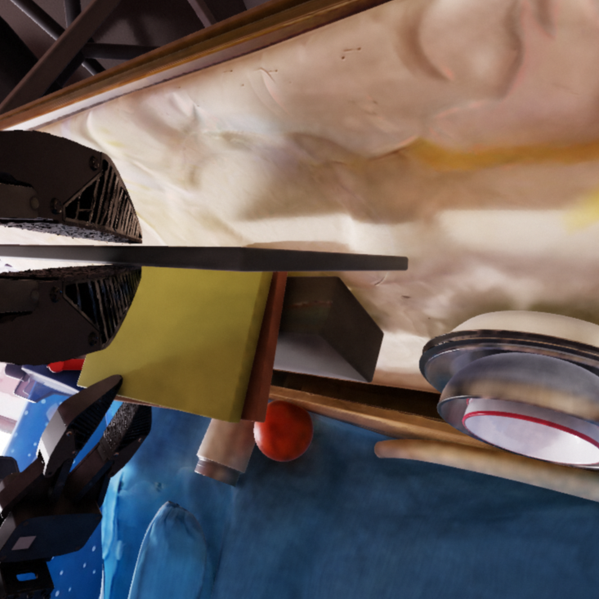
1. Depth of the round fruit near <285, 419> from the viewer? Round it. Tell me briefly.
Close to 20 inches.
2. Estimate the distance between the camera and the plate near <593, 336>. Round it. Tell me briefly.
About 10 inches.
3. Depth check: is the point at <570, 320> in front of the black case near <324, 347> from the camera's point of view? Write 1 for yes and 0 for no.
1
